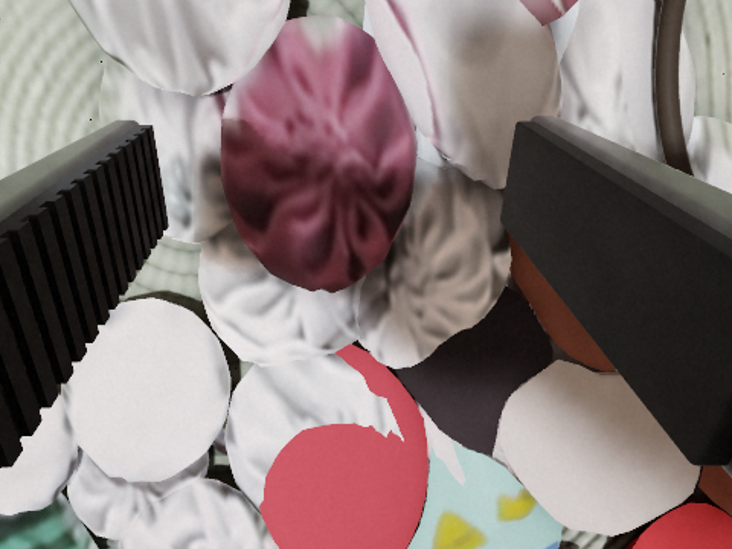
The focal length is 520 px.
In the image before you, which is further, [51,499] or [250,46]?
[51,499]

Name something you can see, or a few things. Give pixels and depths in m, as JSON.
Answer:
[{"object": "maroon fabric flower", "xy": [337, 153], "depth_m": 0.137}, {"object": "dark brown cable", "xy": [668, 115], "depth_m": 0.146}]

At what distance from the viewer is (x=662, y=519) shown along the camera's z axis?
0.170m

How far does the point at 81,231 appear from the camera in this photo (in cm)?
6.4

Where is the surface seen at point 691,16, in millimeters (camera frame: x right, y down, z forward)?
(94, -75, 160)

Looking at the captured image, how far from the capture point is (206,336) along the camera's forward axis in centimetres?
15.4

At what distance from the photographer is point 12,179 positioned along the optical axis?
0.062 meters

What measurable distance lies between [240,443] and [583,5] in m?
0.160

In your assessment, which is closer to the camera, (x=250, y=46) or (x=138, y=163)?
(x=138, y=163)

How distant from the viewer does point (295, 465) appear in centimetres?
15.8

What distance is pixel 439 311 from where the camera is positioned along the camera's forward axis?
156mm

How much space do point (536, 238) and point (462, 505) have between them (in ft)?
0.367

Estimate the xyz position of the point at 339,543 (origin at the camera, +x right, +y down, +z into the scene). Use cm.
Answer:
(-0.9, 8.4, 16.3)

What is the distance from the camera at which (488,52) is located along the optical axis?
0.137 meters

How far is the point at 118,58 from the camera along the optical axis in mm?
131

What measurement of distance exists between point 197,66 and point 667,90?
12.3 centimetres

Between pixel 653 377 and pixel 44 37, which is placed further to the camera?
pixel 44 37

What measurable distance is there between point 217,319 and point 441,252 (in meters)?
0.069
